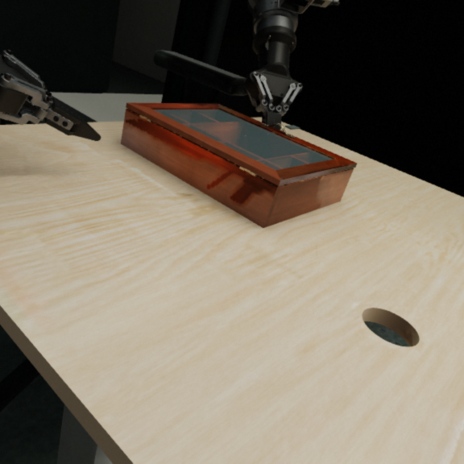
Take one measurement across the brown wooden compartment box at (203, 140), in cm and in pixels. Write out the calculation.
Real size ~ 29.7 cm
Edge pixels: (130, 103), (328, 205)
Size in the image = sqrt((328 - 130)**2 + (205 - 103)**2) = 223 px
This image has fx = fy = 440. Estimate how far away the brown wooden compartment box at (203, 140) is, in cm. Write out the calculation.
Distance from the camera = focal length * real size / size in the image = 440 * 29.7 / 223 = 58.6 cm
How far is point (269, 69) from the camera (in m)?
0.699
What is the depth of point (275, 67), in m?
0.698
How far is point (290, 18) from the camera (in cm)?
71.3
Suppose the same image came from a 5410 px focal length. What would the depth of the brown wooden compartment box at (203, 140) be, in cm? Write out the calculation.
Distance from the camera = focal length * real size / size in the image = 5410 * 29.7 / 223 = 720.5 cm
